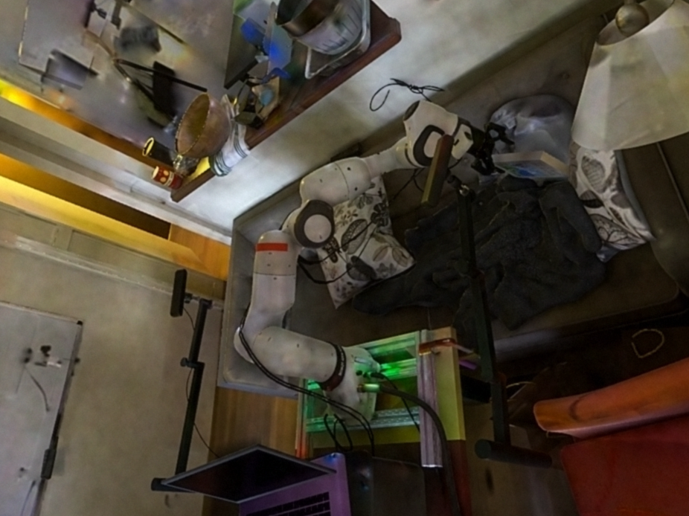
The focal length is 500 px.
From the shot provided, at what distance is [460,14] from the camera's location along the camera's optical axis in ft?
4.952

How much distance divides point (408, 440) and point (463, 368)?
682mm

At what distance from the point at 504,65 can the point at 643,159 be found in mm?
607

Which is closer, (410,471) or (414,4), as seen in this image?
(410,471)

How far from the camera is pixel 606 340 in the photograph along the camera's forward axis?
169.1 centimetres

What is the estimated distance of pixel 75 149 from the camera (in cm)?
203.8

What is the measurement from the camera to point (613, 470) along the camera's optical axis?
4.195ft

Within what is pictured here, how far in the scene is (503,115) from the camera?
1.576m

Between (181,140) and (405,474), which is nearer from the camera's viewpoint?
(405,474)

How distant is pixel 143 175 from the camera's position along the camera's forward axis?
224.7 cm

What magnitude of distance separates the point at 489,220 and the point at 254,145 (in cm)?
91.2

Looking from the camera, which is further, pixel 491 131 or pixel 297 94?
pixel 297 94

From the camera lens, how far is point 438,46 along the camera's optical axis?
5.298 ft

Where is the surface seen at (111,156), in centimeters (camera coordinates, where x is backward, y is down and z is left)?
(-215.2, -44.6, 102.3)

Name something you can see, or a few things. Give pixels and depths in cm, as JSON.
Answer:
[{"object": "round metal container", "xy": [305, 12], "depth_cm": 143.6}, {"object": "wooden bowl", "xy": [207, 138], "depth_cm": 189.2}, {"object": "patterned pillow", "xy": [610, 190], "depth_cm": 124.0}, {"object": "book", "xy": [514, 166], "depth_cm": 152.2}]

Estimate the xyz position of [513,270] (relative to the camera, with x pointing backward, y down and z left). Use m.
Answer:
(-1.594, 0.035, -0.525)

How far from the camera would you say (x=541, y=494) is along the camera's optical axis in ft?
6.029

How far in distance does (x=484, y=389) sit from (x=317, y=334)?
0.707m
